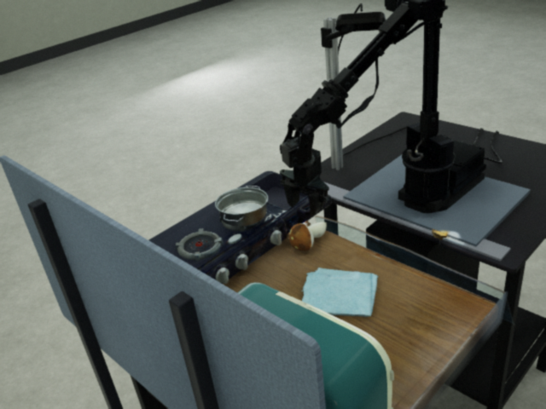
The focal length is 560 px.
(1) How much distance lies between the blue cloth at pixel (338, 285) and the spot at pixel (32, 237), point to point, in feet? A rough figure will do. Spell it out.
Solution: two feet
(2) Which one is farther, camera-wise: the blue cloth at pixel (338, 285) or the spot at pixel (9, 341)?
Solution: the spot at pixel (9, 341)
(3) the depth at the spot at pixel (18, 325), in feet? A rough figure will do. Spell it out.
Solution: seven feet
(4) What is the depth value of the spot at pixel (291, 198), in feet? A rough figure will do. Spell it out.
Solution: three feet
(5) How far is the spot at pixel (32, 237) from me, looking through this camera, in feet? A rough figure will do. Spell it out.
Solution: three feet
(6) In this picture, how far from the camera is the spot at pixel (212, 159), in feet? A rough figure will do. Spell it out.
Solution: ten feet
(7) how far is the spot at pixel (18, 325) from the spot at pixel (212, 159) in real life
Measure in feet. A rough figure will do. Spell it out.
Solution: four feet
